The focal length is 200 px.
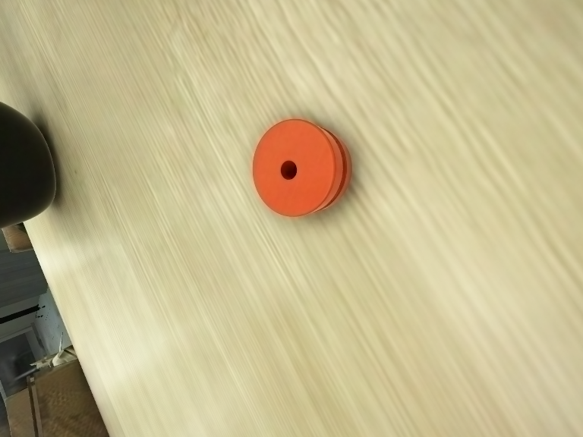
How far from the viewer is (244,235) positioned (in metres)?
0.12

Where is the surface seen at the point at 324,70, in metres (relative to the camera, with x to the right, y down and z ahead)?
(0.014, -0.061, 0.083)

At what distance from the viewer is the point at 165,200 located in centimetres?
15.6

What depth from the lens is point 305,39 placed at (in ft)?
0.28

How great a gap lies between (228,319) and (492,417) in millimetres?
138

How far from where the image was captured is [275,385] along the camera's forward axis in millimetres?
132

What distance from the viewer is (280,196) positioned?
0.08 meters

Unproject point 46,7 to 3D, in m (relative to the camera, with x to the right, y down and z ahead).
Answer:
(-0.241, -0.207, 0.199)

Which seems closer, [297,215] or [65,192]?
[297,215]

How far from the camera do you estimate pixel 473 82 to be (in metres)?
0.06

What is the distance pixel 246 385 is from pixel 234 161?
157 millimetres

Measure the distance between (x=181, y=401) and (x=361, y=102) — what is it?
29.9 centimetres

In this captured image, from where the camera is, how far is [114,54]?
0.16 m

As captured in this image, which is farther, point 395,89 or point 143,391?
point 143,391

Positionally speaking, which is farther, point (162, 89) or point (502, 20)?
point (162, 89)

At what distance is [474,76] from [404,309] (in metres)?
0.09

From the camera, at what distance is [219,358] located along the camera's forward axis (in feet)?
0.52
